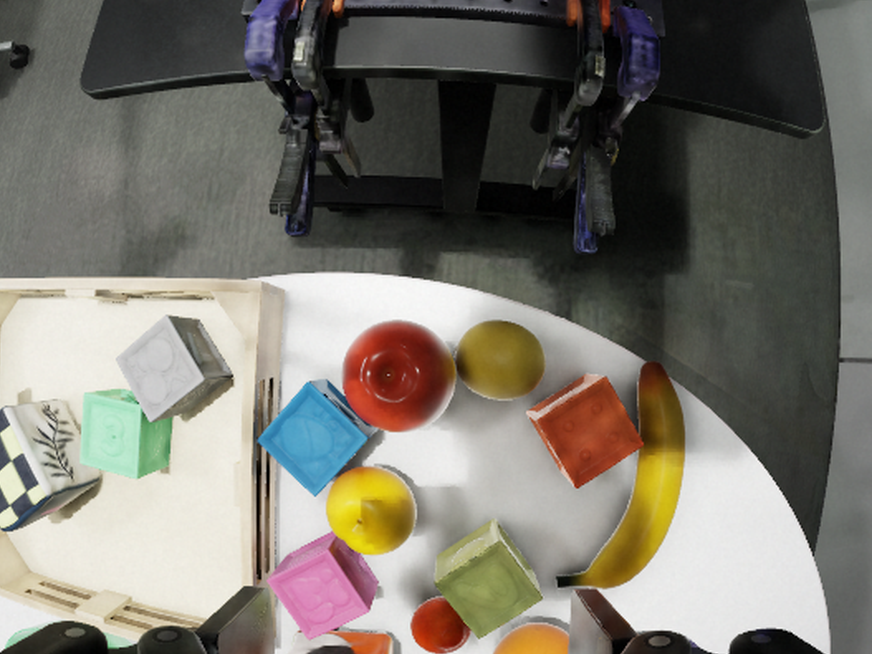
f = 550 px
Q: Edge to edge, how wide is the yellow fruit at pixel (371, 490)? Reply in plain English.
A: A gripper closing on the yellow fruit at pixel (371, 490) needs an opening of about 6.2 cm.
